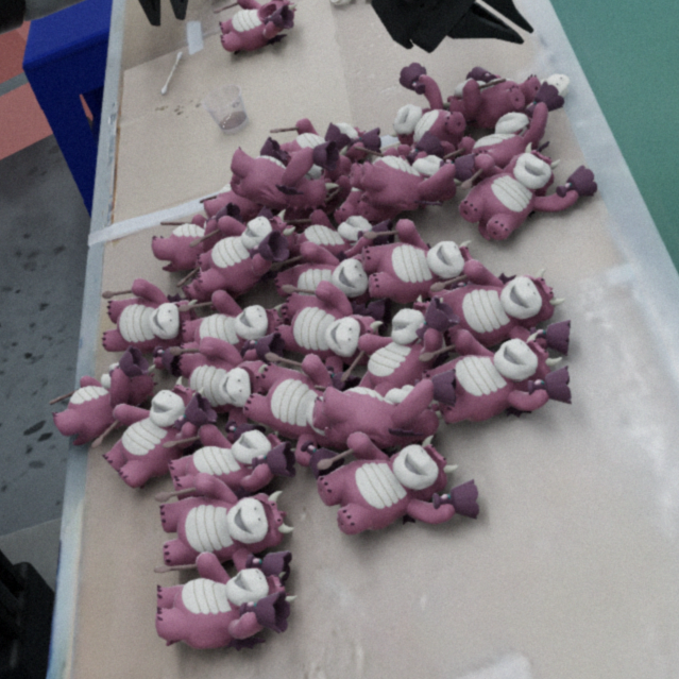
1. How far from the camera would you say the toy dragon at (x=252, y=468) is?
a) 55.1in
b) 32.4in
b)
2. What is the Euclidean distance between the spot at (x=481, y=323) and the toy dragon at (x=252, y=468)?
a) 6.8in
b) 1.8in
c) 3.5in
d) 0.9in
a)
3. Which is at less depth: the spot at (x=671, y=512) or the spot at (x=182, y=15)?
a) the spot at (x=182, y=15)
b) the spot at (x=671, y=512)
b)
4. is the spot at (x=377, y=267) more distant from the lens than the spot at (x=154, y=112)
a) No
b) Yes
a)
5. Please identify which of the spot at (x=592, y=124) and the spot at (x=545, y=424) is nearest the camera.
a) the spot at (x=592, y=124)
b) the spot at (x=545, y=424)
b)
